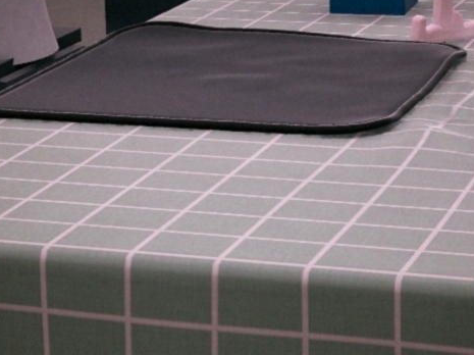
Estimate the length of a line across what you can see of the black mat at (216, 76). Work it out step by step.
Physical size: about 28.8 cm
Edge pixels: (46, 67), (433, 89)
Apparent size = sqrt((433 - 46)^2 + (89 - 67)^2) = 388 px
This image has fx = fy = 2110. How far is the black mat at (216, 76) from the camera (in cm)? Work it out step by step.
Depth = focal length * physical size / apparent size = 2110 * 28.8 / 388 = 156.6 cm
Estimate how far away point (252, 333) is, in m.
1.076
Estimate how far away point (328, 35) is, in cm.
161.6
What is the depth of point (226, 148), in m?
1.310
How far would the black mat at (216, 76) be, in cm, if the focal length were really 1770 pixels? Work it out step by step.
Depth = focal length * physical size / apparent size = 1770 * 28.8 / 388 = 131.4 cm
